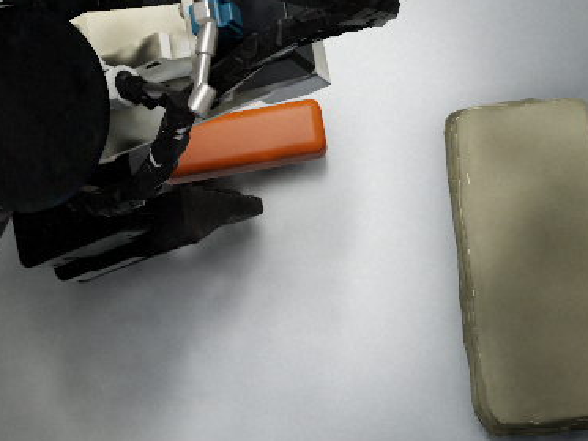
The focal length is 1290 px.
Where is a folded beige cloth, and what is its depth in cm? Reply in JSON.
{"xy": [565, 370], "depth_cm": 52.2}
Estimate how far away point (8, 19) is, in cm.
34.7
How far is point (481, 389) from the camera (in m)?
0.535
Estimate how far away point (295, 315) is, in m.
0.560
